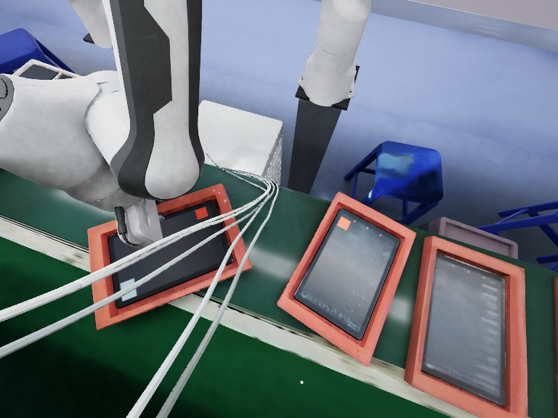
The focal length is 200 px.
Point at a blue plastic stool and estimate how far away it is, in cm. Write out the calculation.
Pixel: (412, 171)
Edge pixels: (364, 158), (441, 199)
Size in the image = √((441 − 364)² + (199 − 158)²) = 87 px
Physical size ≈ 40.7 cm
Distance = focal length × physical size / size in the image = 200 × 40.7 / 87 = 93.6 cm
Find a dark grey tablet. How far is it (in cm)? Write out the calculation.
Pixel: (461, 307)
Edge pixels: (462, 389), (477, 267)
Size in the image = √((477 − 462)² + (389 − 267)²) = 123 px
Physical size ≈ 24.1 cm
Distance = focal length × physical size / size in the image = 200 × 24.1 / 123 = 39.2 cm
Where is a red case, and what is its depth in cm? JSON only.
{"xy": [109, 319], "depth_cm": 36.8}
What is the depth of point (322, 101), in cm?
60.6
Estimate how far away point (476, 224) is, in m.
1.264
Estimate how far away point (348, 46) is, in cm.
47.5
